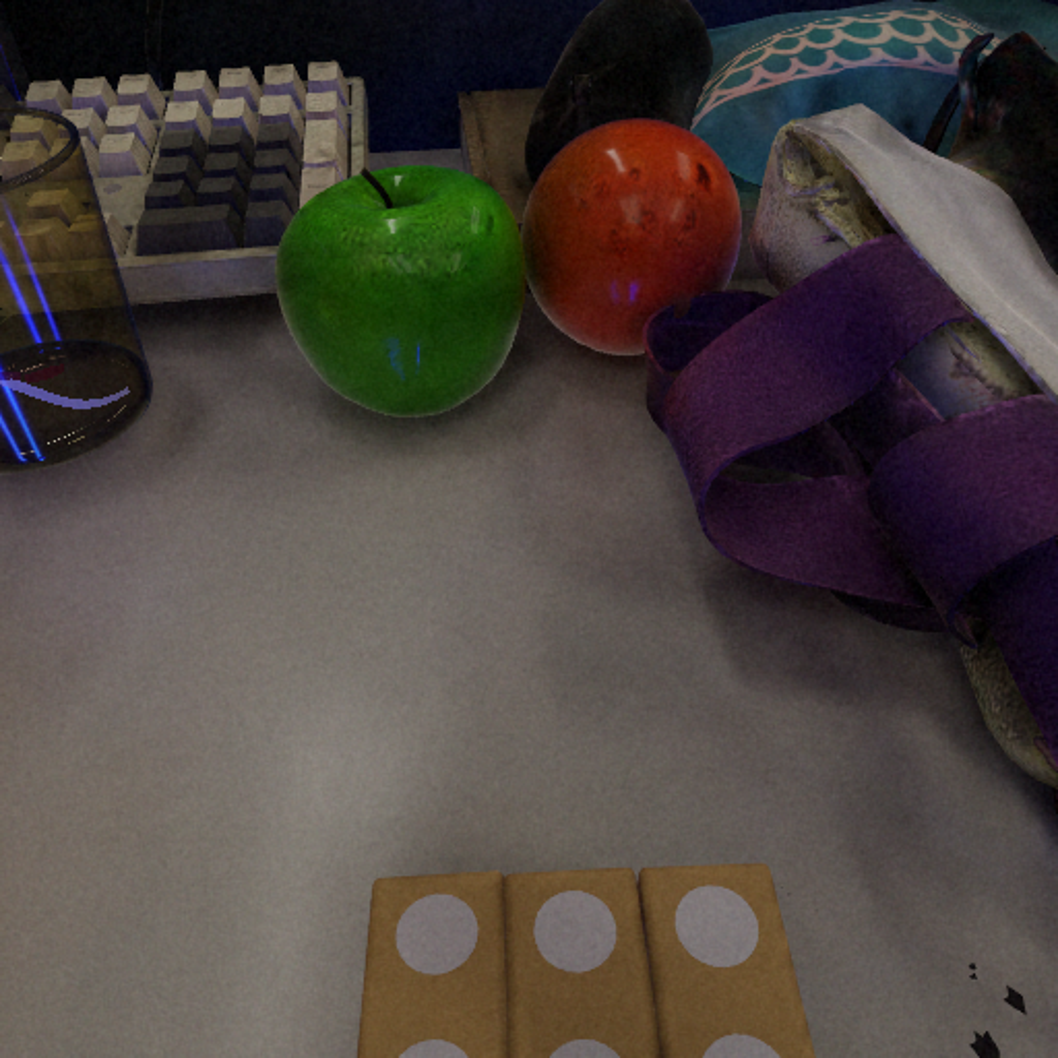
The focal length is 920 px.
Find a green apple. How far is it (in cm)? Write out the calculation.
Position in the image: (447, 296)
Edges: (400, 165), (400, 416)
Size in the image = 416 - 165 = 251 px
True size: about 8.1 cm
Depth = focal length * true size / size in the image = 920 * 8.1 / 251 = 29.7 cm
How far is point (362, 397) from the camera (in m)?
0.299
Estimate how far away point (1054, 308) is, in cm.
23.3
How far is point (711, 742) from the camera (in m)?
0.216
